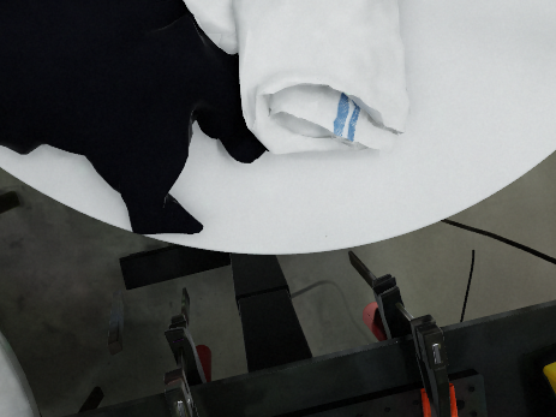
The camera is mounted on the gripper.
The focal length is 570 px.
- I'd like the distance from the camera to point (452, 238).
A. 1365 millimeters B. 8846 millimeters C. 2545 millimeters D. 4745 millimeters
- A.
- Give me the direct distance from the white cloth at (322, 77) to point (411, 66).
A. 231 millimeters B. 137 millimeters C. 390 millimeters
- B.
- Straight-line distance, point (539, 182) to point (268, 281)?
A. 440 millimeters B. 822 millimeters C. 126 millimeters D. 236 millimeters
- B.
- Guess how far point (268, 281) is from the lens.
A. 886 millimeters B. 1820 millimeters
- A.
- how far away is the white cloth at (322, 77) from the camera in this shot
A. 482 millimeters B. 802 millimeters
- A.
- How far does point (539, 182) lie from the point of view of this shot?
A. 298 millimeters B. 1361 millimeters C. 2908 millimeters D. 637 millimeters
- B.
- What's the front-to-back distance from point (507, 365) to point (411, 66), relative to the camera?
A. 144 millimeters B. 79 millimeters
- B.
